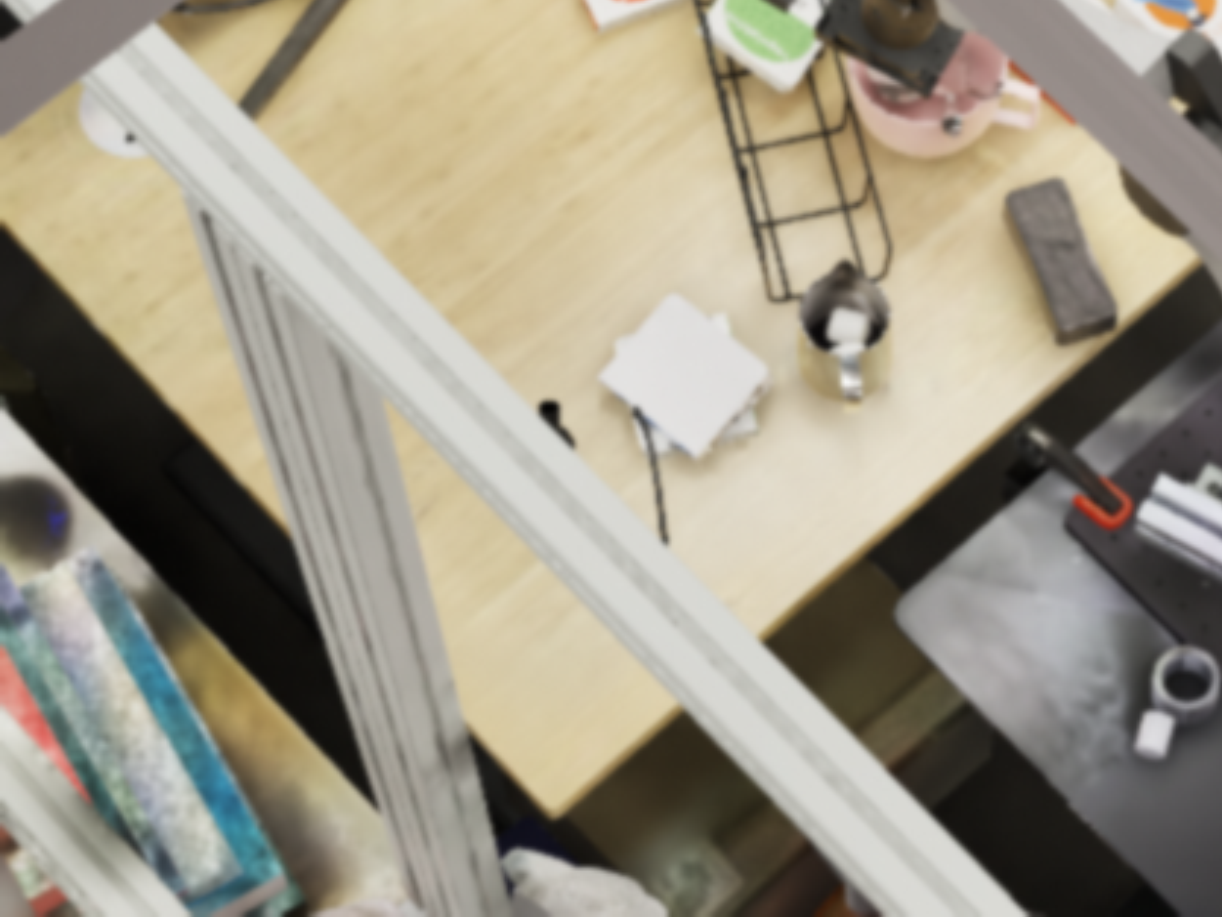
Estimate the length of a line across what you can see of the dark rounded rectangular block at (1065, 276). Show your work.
Real size ≈ 12.9 cm
Edge pixels: (1028, 186), (1090, 336)
Size in the image = √((1090 - 1028)² + (336 - 186)²) = 162 px
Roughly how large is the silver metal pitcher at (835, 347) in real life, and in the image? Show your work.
Real size ≈ 9.2 cm
Edge pixels: (806, 380), (884, 293)
Size in the image = √((884 - 806)² + (380 - 293)²) = 117 px
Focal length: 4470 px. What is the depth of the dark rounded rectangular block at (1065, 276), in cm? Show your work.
Distance from the camera = focal length × real size / size in the image = 4470 × 12.9 / 162 = 355.9 cm
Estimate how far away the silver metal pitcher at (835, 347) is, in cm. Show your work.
Distance from the camera = focal length × real size / size in the image = 4470 × 9.2 / 117 = 351.5 cm
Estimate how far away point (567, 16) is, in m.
3.548
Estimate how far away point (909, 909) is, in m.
2.024
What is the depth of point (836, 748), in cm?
205.5
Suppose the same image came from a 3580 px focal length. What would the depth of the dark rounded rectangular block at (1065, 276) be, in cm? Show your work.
Distance from the camera = focal length × real size / size in the image = 3580 × 12.9 / 162 = 285.1 cm
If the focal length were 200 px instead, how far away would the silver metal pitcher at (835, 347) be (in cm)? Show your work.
Distance from the camera = focal length × real size / size in the image = 200 × 9.2 / 117 = 15.7 cm
